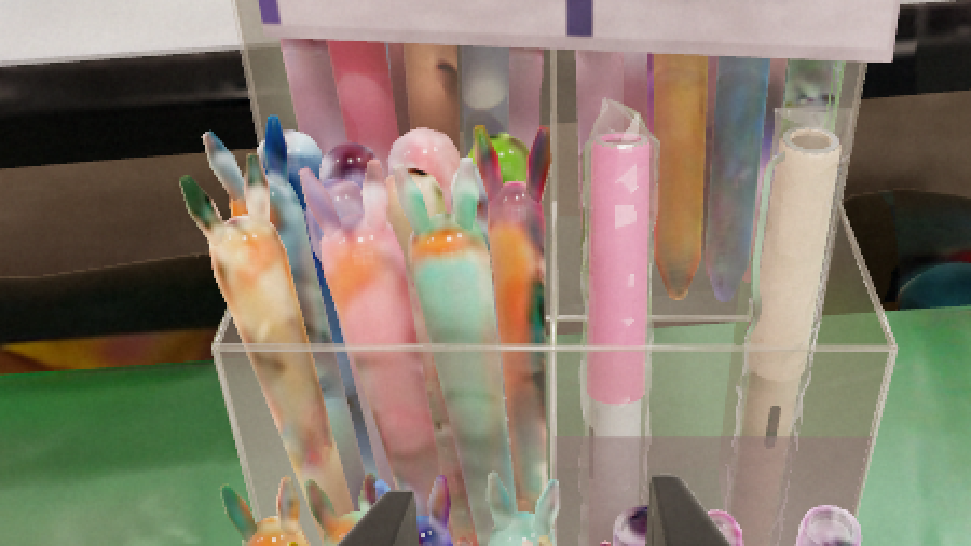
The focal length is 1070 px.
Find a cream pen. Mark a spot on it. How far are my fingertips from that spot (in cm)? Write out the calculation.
Where the fingertips would meet: at (531, 525), depth: about 11.7 cm
Cream pen: at (799, 188), depth: about 21.1 cm
Ahead = object depth - fingertip depth = 21.1 - 11.7 = 9.4 cm
Right of the fingertips: about 5.1 cm
Down from the fingertips: about -4.5 cm
Total distance = sqrt(ahead^2 + right^2 + down^2) = sqrt(9.4^2 + 5.1^2 + (-4.5)^2) = 11.6 cm
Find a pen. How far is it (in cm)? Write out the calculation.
Location: (264, 275)
Opposite edges: (214, 269), (284, 246)
Size in the image = sqrt((284 - 214)^2 + (269 - 246)^2) = 74 px
True size: about 1.3 cm
Distance = focal length * true size / size in the image = 1070 * 1.3 / 74 = 18.8 cm
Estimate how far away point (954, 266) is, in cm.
79.2
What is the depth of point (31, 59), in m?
0.34
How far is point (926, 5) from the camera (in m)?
0.39
